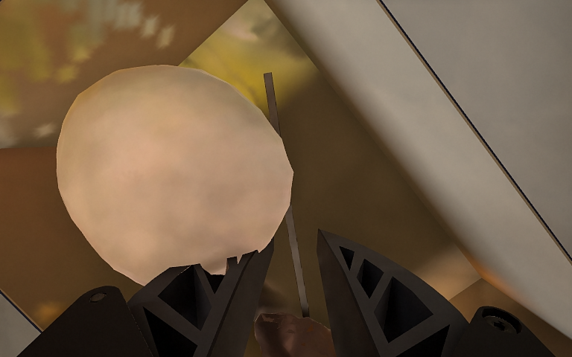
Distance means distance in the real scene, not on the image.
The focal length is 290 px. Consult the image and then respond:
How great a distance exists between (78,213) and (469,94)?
0.093m

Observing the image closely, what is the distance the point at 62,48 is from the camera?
3.00 inches

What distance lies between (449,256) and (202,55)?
0.141 metres

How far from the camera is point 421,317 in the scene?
0.215 feet

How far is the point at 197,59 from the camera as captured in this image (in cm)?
12.1

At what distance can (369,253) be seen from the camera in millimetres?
89

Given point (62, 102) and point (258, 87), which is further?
point (258, 87)

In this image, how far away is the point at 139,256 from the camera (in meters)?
0.072

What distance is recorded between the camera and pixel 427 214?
128 millimetres

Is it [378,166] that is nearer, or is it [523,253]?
[523,253]

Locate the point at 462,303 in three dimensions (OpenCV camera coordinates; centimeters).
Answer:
(7.8, 5.6, 12.7)

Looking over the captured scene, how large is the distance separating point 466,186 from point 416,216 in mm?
52

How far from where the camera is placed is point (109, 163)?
2.61 inches

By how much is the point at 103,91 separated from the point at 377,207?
0.357 feet

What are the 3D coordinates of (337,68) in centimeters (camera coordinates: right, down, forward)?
(1.8, -3.8, 10.0)

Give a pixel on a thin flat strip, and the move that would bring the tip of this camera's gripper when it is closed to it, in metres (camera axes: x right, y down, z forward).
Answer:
[301, 288], offset (0.004, 0.021, 0.016)

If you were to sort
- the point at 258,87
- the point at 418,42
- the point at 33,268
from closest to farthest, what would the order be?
the point at 418,42, the point at 33,268, the point at 258,87

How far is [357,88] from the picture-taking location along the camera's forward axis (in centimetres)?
9.7
